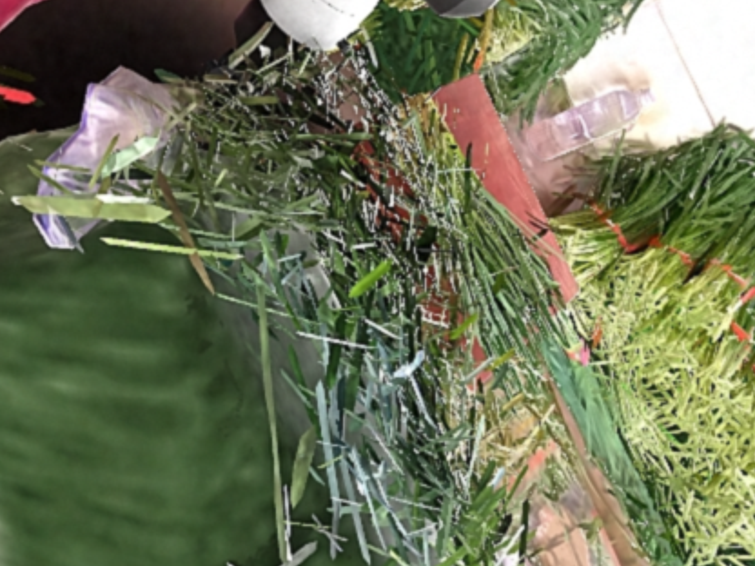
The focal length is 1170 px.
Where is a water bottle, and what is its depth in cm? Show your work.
Location: (614, 115)
Edges: (530, 147), (641, 99)
Size in the image = √((641 - 530)² + (147 - 99)²) = 121 px
Real size ≈ 22.5 cm
Depth = focal length · real size / size in the image = 1170 · 22.5 / 121 = 217.6 cm
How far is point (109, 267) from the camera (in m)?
0.65
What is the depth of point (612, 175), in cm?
208.6
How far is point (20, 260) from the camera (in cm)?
71.9
